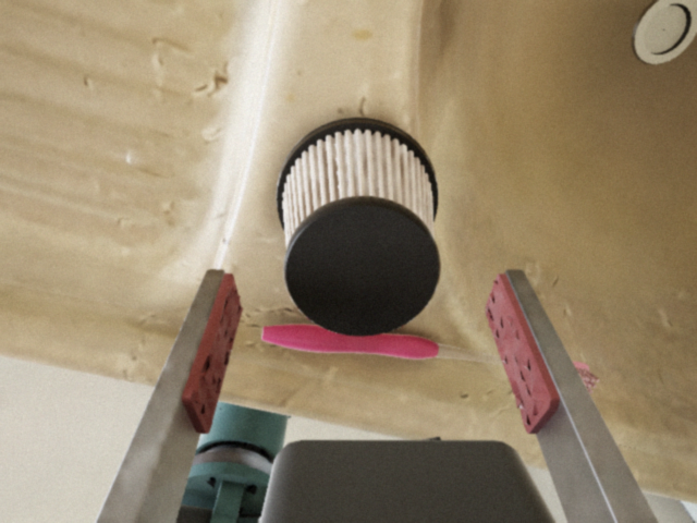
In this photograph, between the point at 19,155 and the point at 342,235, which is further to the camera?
the point at 19,155

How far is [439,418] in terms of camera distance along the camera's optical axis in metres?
0.235

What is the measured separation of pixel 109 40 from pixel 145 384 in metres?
0.173

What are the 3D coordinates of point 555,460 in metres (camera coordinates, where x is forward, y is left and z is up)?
(0.085, -0.045, -0.043)

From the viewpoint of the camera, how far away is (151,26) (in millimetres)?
189

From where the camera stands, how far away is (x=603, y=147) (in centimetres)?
35.0

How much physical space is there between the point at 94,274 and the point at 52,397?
52.74 inches

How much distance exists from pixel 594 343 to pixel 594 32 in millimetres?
250

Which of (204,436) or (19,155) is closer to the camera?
(19,155)

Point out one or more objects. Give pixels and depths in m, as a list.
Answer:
- pink toothbrush (382,342): 0.198 m

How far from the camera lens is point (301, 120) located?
0.155 meters

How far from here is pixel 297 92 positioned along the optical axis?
0.150 m

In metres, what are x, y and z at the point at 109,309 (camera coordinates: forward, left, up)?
(0.201, 0.123, -0.025)

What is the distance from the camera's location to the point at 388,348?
19.9 centimetres

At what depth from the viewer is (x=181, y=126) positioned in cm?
20.1

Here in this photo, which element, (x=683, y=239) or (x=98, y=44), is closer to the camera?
(x=98, y=44)

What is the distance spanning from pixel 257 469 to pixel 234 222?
31.9 centimetres

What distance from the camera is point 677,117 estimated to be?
1.131 feet
